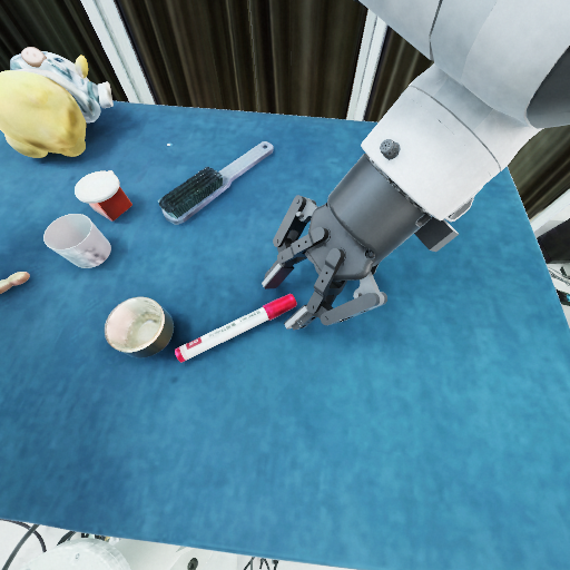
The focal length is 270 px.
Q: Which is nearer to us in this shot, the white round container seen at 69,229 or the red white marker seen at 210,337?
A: the red white marker
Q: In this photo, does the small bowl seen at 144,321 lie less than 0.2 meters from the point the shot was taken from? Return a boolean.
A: false
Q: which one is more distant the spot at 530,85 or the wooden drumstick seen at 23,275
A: the wooden drumstick seen at 23,275
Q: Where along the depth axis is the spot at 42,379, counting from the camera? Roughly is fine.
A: 0.29 meters
